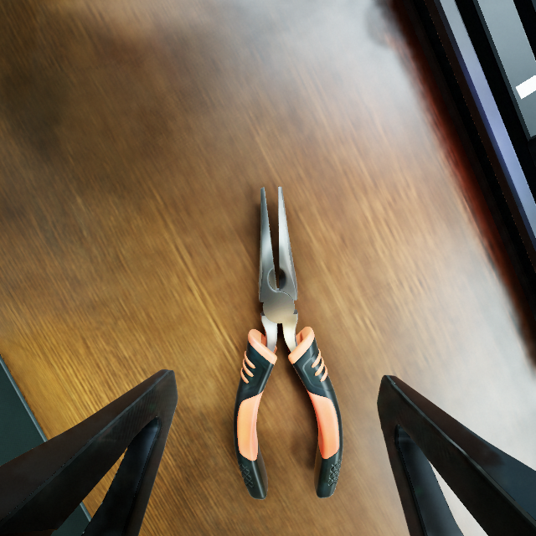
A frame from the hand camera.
- left or right of the gripper, the spot at [478, 169]?
- right
- Nearer to the end effector: the spot at [258, 192] or the spot at [517, 110]?
- the spot at [258, 192]
- How far in the gripper's pointing direction does the spot at [478, 169] lie beyond the fingertips? No need to be exact.
- roughly 0.07 metres
